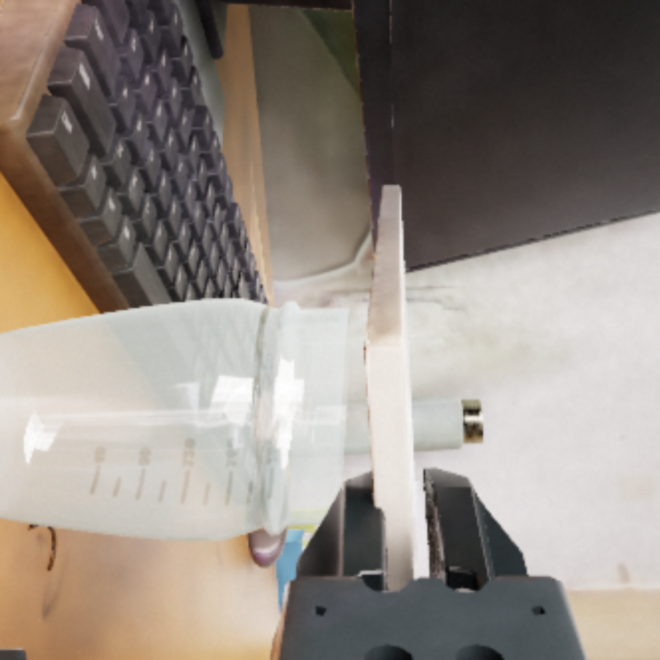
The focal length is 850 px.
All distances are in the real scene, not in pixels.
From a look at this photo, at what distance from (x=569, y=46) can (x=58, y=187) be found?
13.47 inches

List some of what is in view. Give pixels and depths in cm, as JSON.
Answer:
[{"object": "clear container", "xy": [110, 386], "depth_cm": 22.7}, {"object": "black keyboard", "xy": [86, 52], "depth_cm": 27.7}]

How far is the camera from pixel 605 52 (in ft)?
1.68

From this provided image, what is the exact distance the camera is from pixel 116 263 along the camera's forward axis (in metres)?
0.32

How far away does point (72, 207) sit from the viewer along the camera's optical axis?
288 mm

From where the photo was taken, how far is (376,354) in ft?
0.48

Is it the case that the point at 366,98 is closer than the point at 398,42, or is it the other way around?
the point at 398,42

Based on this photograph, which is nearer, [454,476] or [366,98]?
[454,476]

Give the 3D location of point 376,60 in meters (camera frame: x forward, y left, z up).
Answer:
(0.472, -0.026, 0.152)

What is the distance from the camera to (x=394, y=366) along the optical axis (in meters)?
0.15

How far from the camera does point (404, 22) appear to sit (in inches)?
17.64

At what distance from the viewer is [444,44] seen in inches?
18.59

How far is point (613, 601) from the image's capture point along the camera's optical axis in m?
0.94

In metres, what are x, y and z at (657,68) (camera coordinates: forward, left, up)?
(0.540, -0.214, 0.172)

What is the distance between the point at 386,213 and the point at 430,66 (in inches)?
10.06

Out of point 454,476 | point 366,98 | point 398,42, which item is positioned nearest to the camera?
point 454,476

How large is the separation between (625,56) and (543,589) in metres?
0.49

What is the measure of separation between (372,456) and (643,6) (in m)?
0.42
